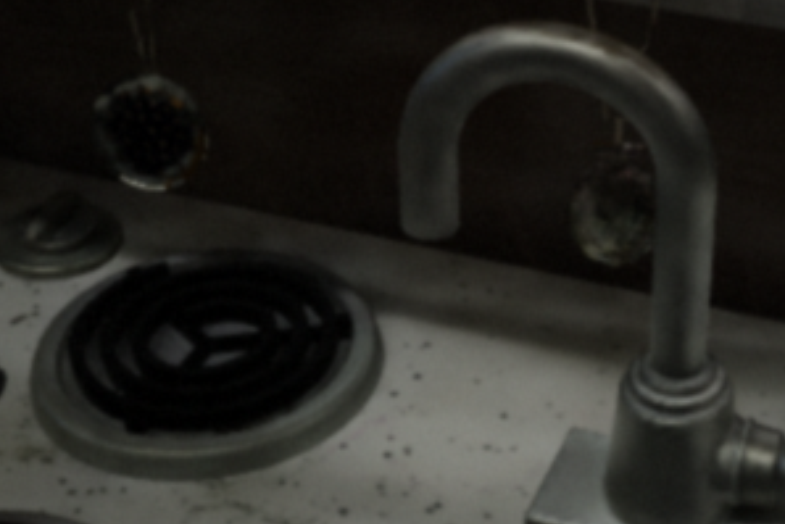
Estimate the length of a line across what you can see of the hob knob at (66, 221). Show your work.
Actual size ≈ 3.5 cm
Opposite edges: (23, 249), (92, 206)
Apparent size = √((92 - 23)² + (249 - 206)²) = 81 px
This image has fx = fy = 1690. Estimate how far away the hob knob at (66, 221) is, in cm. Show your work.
Depth = focal length · actual size / apparent size = 1690 · 3.5 / 81 = 73.0 cm
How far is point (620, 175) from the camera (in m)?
0.626
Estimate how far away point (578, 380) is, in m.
0.668
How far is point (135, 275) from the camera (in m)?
0.686
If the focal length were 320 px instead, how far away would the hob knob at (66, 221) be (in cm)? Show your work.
Depth = focal length · actual size / apparent size = 320 · 3.5 / 81 = 13.8 cm
